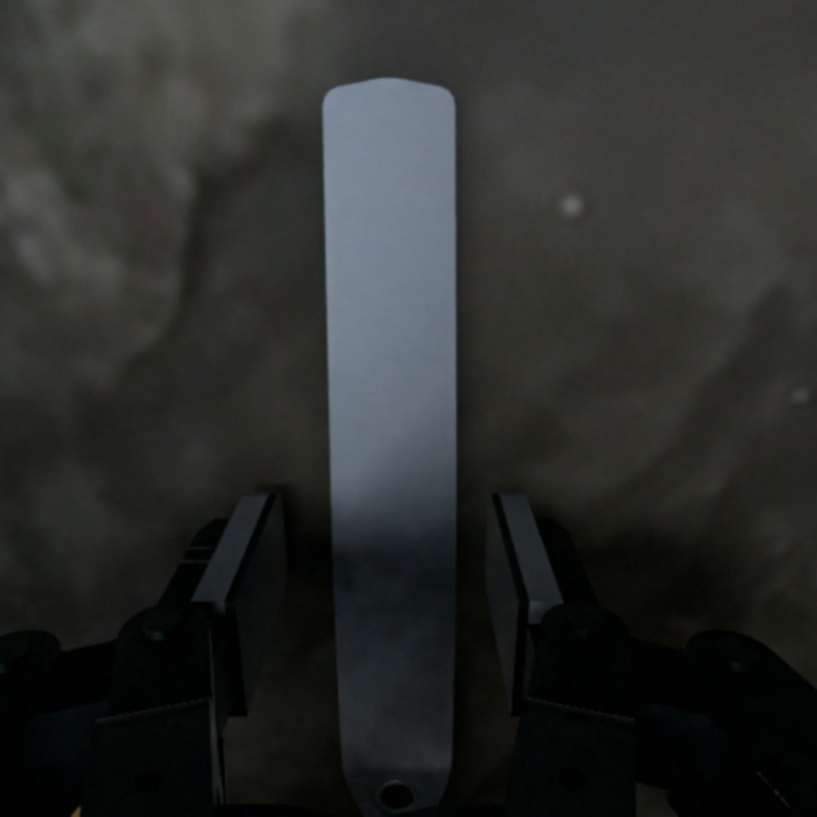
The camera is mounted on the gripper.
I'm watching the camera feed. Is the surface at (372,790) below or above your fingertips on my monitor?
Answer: Below.
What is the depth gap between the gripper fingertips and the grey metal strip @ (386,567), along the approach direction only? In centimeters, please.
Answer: 0.6
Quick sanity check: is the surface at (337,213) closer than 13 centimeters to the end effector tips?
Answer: Yes.
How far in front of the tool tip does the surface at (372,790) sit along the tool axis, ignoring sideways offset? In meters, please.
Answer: 0.007
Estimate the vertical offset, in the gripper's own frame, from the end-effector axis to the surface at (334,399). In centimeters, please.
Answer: up 2.9
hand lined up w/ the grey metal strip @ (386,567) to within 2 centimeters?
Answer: Yes.
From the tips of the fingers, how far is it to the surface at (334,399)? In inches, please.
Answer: 1.2
